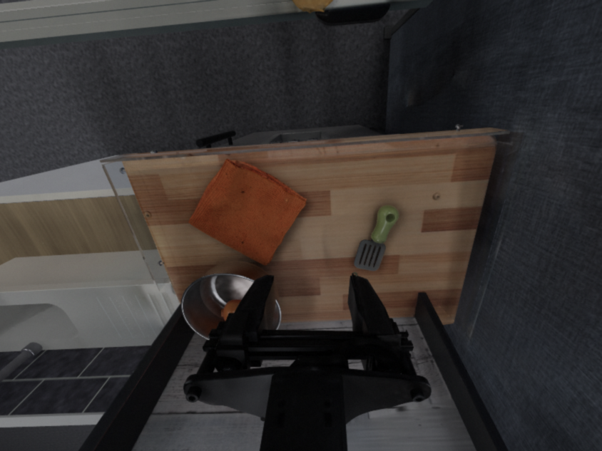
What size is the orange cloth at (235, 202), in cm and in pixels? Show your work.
Real span ≈ 10.2 cm
Opposite edges: (207, 186), (286, 232)
Apparent span = sqrt((286 - 207)^2 + (232 - 186)^2) = 91 px
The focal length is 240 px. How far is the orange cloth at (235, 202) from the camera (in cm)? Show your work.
Distance = focal length * real span / apparent span = 240 * 10.2 / 91 = 26.9 cm
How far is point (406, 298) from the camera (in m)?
0.345
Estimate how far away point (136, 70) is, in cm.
73.5
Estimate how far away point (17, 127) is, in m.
0.807
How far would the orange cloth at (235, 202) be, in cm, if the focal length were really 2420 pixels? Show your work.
Distance = focal length * real span / apparent span = 2420 * 10.2 / 91 = 271.3 cm
